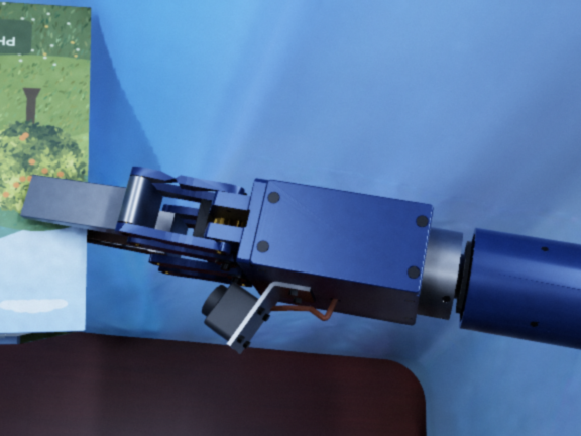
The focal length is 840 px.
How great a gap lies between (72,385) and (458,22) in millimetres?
610

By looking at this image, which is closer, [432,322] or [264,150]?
[264,150]

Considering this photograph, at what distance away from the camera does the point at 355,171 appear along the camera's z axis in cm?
65.1

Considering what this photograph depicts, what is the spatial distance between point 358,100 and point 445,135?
80mm

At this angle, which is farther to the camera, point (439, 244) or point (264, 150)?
point (264, 150)

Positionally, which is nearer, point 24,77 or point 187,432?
point 24,77

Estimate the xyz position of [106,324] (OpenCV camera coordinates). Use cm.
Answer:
(-19.6, 11.3, 89.5)

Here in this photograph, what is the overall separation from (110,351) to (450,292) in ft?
2.100

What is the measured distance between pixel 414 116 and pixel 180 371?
0.490 metres

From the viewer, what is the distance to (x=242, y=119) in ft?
1.733

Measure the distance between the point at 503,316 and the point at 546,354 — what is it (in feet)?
1.256

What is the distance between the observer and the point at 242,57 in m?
0.443

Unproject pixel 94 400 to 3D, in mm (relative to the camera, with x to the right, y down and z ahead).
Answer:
(-212, 197, 911)

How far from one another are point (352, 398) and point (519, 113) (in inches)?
20.22

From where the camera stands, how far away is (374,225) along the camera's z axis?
0.362 meters

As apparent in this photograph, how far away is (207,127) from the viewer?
0.489 meters

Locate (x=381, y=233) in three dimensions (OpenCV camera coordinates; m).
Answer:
(0.040, 0.007, 0.361)

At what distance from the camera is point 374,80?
545 mm

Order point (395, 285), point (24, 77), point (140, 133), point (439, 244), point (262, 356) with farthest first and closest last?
point (262, 356) → point (140, 133) → point (24, 77) → point (439, 244) → point (395, 285)

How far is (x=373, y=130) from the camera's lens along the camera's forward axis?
0.600 m

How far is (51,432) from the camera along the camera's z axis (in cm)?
88.4

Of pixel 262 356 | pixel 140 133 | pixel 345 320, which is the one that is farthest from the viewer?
pixel 262 356

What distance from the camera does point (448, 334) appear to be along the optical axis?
37.35 inches
